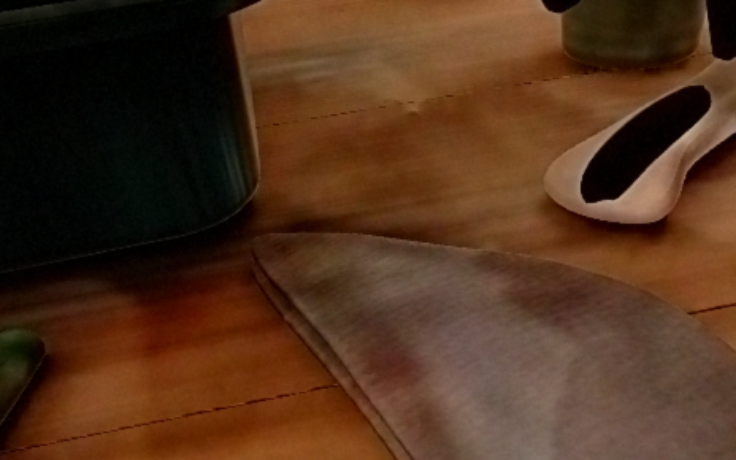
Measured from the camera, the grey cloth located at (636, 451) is 11 centimetres away.
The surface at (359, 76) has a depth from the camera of 31 centimetres.
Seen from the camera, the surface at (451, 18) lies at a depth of 36 centimetres.
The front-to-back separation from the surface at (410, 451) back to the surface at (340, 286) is 4 centimetres.
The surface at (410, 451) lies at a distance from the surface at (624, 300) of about 6 centimetres.
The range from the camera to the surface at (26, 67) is 17 centimetres.
